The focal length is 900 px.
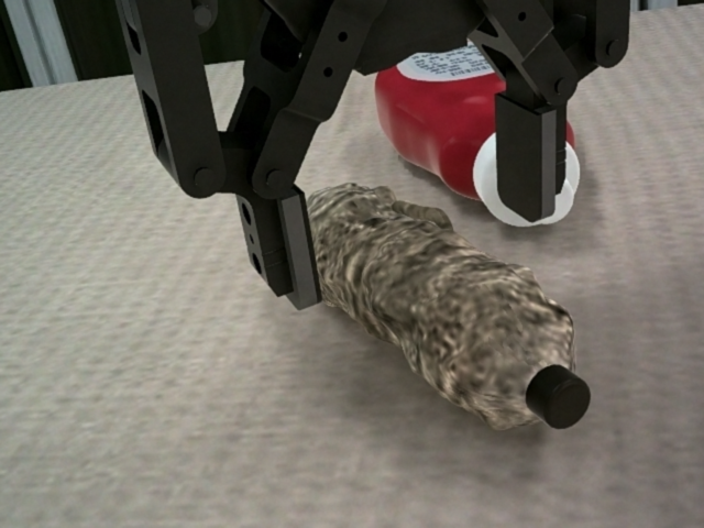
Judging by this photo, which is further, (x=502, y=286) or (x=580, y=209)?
(x=580, y=209)

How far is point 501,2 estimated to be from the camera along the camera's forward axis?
0.23 m

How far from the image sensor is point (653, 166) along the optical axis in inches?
15.54

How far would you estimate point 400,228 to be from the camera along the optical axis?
286 mm

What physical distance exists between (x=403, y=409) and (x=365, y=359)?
0.105ft

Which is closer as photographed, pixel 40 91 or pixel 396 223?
pixel 396 223

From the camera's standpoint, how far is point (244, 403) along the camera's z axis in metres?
0.29

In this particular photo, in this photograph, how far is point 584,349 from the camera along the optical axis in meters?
0.28

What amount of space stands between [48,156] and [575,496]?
42.4 centimetres

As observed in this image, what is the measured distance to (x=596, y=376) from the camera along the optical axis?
0.884 ft

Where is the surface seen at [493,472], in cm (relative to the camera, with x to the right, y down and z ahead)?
(3.8, 5.5, 24.0)

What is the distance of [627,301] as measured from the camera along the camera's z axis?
30.3 centimetres

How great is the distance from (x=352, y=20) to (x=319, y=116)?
0.02m

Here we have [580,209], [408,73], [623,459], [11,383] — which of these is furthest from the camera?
[408,73]

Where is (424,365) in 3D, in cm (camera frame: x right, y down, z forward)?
(2.0, 2.8, 25.2)

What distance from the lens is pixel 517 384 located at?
9.03 inches

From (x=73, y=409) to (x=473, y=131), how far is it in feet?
0.60
